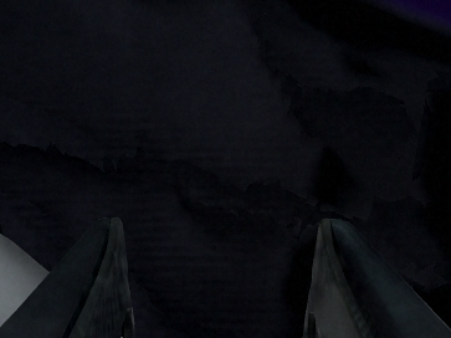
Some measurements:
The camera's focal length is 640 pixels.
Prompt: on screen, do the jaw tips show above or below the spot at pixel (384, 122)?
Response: Below.

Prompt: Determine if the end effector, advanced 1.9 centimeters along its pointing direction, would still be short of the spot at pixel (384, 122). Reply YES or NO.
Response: YES.

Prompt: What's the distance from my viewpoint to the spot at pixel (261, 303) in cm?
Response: About 12.2 centimeters.

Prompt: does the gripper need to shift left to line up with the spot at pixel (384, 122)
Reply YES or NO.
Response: NO.

